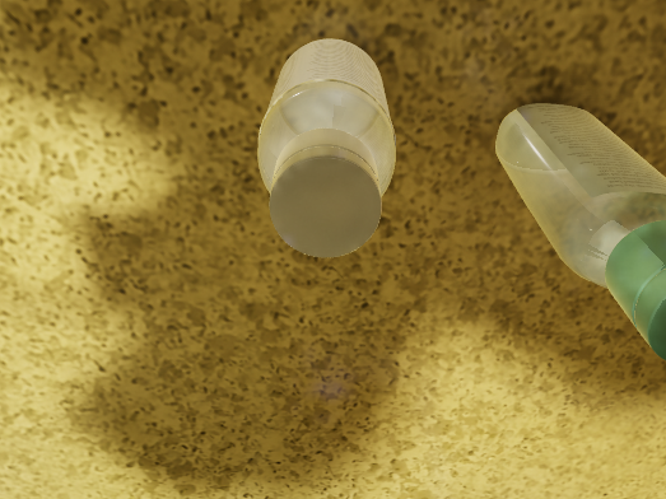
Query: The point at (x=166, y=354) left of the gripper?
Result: yep
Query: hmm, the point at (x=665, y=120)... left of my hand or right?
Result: right
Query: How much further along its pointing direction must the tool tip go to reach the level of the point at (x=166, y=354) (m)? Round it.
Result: roughly 0.17m
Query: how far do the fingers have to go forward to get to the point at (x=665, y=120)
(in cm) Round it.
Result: roughly 16cm
